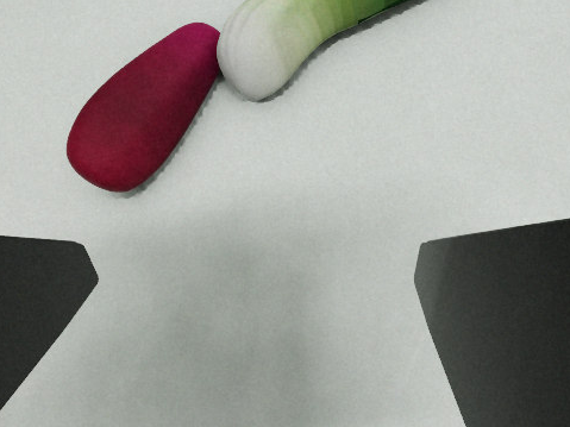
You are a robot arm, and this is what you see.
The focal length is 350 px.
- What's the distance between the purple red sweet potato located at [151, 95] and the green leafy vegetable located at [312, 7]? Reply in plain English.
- roughly 0.095 m
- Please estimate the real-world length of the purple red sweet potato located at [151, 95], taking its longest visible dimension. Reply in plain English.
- 0.106 m end to end.
